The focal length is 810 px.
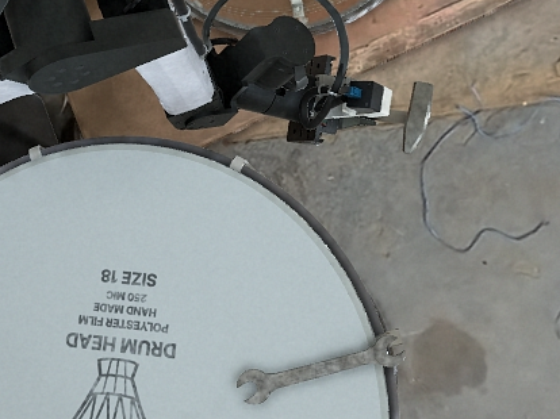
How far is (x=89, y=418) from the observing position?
0.644 meters

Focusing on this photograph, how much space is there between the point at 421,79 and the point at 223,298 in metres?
0.586

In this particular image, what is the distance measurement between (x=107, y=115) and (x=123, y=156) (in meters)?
0.505

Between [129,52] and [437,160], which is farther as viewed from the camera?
[437,160]

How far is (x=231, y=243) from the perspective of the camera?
0.652 metres

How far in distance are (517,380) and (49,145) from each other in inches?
27.54

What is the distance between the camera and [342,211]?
110.6 centimetres

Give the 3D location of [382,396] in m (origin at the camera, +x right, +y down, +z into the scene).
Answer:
(0.077, 0.142, 0.619)

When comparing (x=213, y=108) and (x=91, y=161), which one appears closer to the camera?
(x=91, y=161)

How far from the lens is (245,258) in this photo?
2.127 ft

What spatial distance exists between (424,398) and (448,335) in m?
0.086

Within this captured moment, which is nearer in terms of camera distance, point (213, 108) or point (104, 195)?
point (104, 195)

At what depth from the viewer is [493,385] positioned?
1048 mm

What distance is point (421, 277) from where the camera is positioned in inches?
42.49

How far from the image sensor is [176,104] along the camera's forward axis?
79.6 centimetres

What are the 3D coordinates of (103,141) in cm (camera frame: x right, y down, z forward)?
(-15.1, -5.8, 68.6)

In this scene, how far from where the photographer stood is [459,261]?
1076 millimetres
